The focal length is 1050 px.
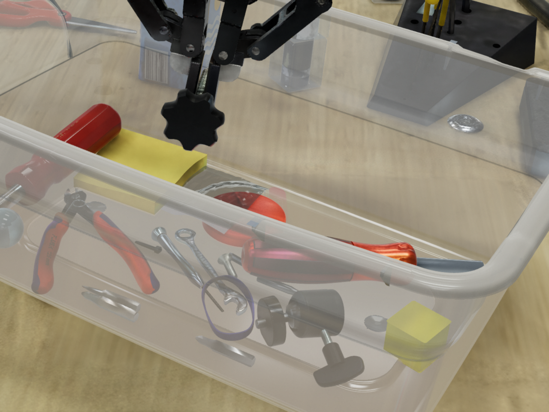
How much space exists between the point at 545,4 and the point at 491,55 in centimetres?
21.7

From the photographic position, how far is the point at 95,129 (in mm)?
770

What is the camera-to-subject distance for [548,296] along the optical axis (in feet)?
2.323

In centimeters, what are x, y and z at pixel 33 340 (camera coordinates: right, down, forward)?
(-14.2, 7.9, 62.1)

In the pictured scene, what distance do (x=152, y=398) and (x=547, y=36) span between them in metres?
0.674

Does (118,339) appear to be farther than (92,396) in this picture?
Yes

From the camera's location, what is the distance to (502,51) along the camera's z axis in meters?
0.967

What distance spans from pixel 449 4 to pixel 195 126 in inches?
19.68

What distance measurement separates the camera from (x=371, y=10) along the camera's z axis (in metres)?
1.104

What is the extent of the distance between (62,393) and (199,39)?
0.698 ft

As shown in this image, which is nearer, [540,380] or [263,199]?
[540,380]

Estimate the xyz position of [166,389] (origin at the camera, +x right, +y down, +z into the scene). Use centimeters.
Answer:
(-6.1, 10.4, 59.8)

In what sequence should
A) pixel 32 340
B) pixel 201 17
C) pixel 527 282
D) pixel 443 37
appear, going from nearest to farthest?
pixel 201 17
pixel 32 340
pixel 527 282
pixel 443 37

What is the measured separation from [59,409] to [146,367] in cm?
5.8

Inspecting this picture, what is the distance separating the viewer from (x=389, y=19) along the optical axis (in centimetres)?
108.8

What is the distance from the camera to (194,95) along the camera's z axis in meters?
0.595

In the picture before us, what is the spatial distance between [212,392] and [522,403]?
0.181 metres

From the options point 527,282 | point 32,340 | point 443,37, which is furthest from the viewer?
point 443,37

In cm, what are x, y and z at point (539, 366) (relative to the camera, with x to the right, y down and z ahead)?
(16.3, 9.9, 64.6)

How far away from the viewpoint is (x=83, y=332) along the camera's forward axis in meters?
0.631

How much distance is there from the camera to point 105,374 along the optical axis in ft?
1.978

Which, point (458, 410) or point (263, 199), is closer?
point (458, 410)

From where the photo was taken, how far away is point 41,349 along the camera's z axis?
61.5 centimetres
